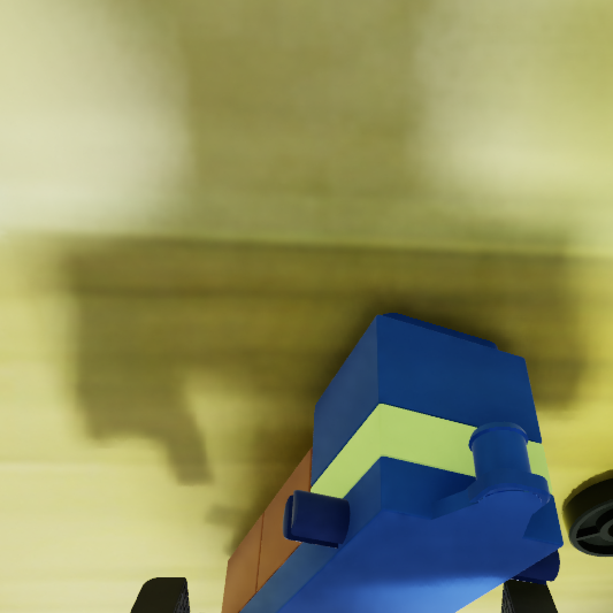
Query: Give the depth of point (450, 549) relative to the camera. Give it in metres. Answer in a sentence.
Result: The estimated depth of point (450, 549) from the camera is 0.098 meters.
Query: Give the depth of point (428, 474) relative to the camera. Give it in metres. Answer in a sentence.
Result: The estimated depth of point (428, 474) from the camera is 0.096 meters.
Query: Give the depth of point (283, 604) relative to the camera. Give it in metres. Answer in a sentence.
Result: The estimated depth of point (283, 604) from the camera is 0.119 meters.
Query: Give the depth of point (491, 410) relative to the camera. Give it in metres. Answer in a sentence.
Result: The estimated depth of point (491, 410) from the camera is 0.109 meters.
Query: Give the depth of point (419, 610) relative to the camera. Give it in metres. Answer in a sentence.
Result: The estimated depth of point (419, 610) from the camera is 0.118 meters.
